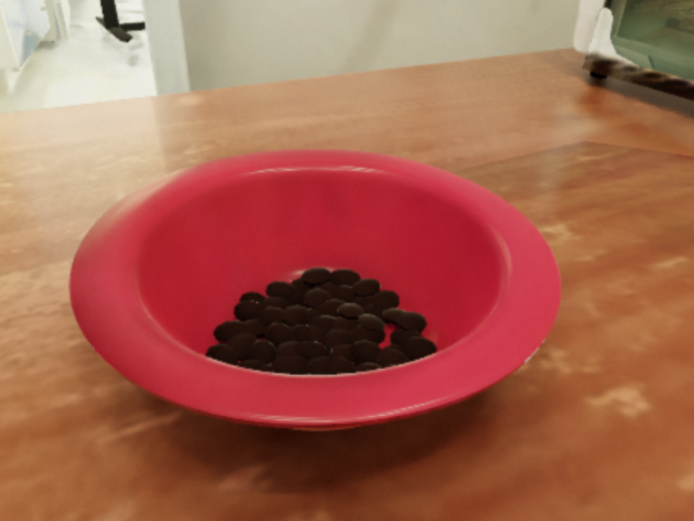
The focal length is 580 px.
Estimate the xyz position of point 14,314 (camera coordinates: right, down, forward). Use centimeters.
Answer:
(-13.2, 2.2, 23.3)

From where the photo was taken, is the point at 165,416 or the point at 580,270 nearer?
the point at 165,416

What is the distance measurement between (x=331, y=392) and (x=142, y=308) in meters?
0.065

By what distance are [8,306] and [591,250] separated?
26.2cm

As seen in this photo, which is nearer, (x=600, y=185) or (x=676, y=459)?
(x=676, y=459)

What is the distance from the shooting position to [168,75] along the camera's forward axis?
1.665m

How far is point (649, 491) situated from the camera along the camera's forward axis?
0.565ft

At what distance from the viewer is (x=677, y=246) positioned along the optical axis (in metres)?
0.287

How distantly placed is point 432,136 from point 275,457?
27.2 centimetres

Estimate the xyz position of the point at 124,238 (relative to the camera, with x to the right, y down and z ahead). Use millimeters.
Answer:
(-73, -7, 192)

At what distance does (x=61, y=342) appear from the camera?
0.723 ft

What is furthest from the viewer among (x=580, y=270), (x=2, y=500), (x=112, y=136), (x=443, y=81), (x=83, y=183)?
(x=443, y=81)

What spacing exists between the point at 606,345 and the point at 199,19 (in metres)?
1.663

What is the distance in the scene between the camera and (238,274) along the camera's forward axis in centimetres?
23.8

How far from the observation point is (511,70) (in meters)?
0.525

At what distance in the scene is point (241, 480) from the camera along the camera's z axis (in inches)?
6.81

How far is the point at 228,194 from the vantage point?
234 mm

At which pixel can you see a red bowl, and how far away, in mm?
(452, 267), 223 mm
